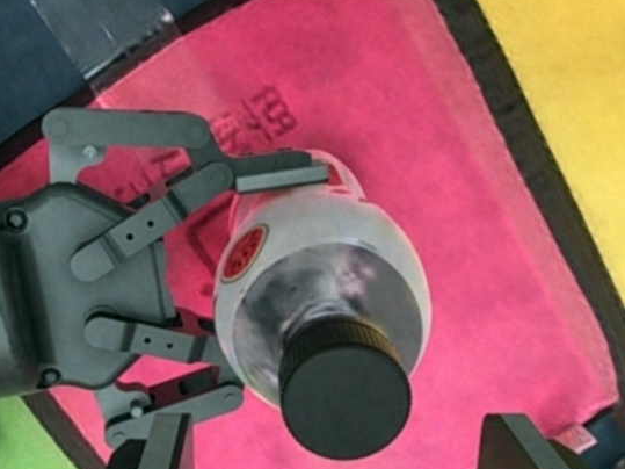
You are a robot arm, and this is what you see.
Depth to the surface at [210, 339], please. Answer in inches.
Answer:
about 10.5 inches
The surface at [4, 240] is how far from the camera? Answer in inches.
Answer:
about 9.0 inches
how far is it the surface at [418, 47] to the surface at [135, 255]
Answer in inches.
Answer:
about 7.1 inches
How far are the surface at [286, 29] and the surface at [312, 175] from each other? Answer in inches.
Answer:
about 4.2 inches
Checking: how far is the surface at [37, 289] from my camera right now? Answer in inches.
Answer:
about 9.6 inches
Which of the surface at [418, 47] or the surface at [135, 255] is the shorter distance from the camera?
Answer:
the surface at [135, 255]
